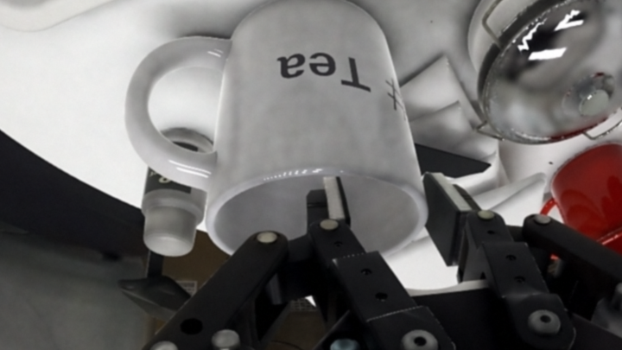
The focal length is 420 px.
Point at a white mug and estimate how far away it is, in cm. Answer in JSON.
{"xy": [273, 129], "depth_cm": 13.1}
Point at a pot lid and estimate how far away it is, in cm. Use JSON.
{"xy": [615, 37], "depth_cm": 13.4}
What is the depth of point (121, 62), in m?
0.20
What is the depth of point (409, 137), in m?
0.15
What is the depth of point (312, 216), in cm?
14.0
